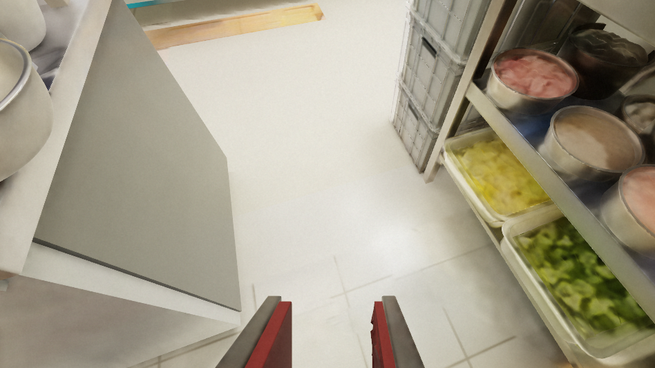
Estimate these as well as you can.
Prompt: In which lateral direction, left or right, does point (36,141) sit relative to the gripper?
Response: Left.

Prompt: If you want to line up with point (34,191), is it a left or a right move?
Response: Left.

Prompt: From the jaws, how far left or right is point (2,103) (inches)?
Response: 10.5 in to the left.

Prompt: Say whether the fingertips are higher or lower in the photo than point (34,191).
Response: Lower.

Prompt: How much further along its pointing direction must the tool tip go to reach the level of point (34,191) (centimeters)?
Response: 21.0 cm.

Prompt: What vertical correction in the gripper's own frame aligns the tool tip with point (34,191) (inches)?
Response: 0.5 in up.

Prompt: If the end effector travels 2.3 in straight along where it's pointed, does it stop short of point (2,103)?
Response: Yes.

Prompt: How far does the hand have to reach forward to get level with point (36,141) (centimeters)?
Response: 17.5 cm.

